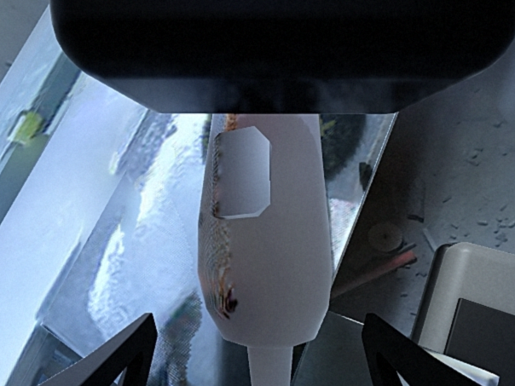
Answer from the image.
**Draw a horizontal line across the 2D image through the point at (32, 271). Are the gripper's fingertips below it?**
yes

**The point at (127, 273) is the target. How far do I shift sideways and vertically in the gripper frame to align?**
left by 100 millimeters, down by 39 millimeters

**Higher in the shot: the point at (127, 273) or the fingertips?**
the point at (127, 273)

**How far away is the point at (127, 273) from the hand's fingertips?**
137 millimeters

